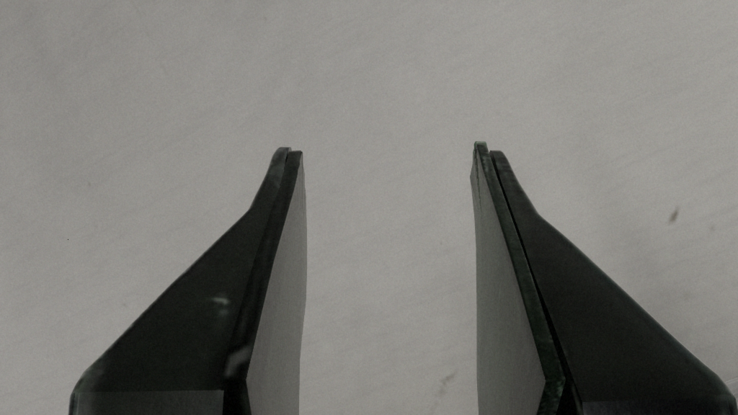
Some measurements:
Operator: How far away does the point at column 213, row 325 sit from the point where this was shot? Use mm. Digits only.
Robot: 129
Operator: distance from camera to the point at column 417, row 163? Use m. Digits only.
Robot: 0.358
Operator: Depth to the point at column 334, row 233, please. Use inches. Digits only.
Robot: 14.9
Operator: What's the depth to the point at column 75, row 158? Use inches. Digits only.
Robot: 16.8
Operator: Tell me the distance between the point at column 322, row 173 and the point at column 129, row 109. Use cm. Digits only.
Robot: 10.2
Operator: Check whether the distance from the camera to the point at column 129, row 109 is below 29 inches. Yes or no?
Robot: yes
